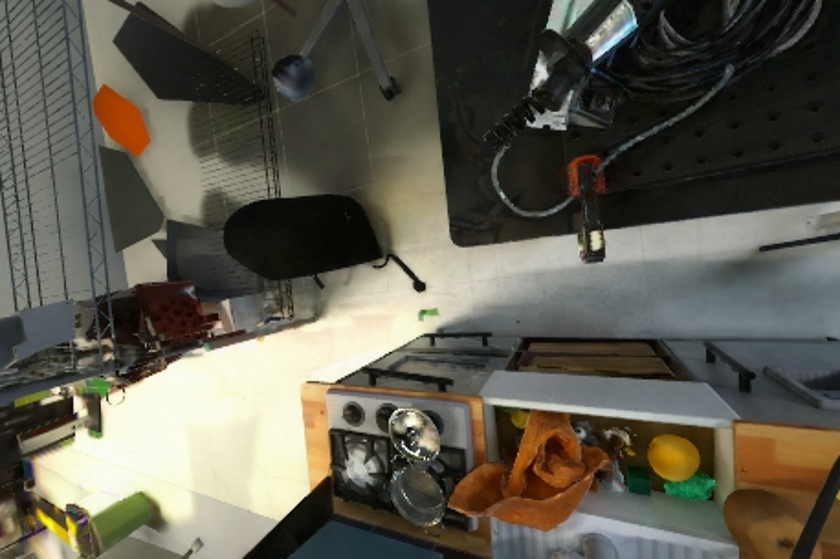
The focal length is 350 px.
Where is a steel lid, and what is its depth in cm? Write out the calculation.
Location: (408, 429)
Opposite edges: (392, 412), (436, 456)
Size in the image = √((436 - 392)² + (456 - 412)²) = 62 px
Real size ≈ 10.0 cm
Distance = focal length × real size / size in the image = 350 × 10.0 / 62 = 56.5 cm
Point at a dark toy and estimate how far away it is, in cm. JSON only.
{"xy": [618, 440], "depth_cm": 55.3}
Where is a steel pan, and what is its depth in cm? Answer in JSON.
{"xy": [411, 501], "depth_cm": 61.8}
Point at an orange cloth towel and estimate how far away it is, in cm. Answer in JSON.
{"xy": [571, 468], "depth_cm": 51.3}
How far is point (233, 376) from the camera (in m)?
1.709
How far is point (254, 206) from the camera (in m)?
1.055
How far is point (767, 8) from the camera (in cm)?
29.0
